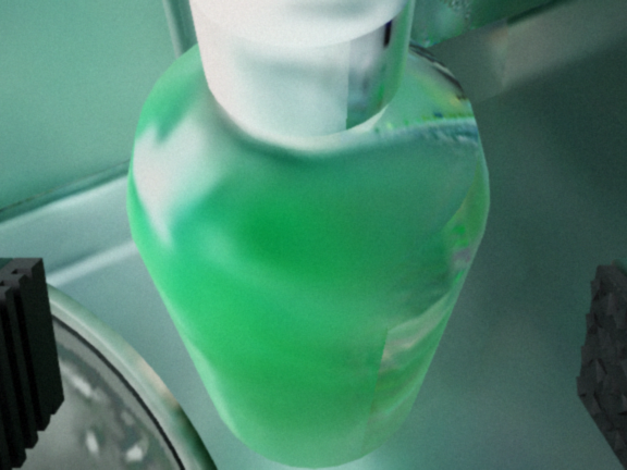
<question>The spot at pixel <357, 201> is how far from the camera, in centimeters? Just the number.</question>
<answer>10</answer>
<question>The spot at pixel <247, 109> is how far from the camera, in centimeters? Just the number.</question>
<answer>9</answer>
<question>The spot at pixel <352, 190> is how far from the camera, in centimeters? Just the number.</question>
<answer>10</answer>
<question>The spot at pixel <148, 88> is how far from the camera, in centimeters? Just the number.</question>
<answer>21</answer>
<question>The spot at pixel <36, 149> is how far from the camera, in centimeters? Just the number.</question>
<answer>21</answer>
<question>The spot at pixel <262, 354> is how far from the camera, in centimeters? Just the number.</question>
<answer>12</answer>
